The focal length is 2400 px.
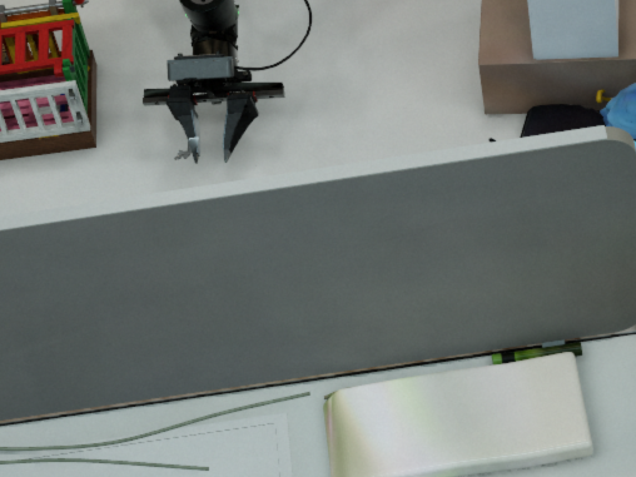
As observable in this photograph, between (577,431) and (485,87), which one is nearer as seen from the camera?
(577,431)

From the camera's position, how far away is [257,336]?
102.33 inches

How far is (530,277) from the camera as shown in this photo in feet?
8.387

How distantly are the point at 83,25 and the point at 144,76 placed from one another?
0.428 ft

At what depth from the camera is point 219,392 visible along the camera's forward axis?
105.99 inches

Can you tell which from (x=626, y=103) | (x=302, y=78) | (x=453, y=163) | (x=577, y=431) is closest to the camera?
(x=453, y=163)

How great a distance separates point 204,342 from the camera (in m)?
2.601

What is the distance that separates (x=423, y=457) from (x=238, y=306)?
256 mm

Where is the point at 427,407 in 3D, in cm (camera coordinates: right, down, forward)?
(11.9, 18.4, 260.6)

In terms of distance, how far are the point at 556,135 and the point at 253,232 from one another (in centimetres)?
32.5

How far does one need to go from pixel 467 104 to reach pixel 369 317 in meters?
0.417

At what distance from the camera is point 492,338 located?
2.636 metres

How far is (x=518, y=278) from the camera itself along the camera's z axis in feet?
8.388

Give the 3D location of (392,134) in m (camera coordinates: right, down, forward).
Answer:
(0.090, -0.125, 2.889)

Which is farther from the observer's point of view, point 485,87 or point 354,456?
point 485,87

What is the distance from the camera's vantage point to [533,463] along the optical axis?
2564 mm

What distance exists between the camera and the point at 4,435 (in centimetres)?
269.5
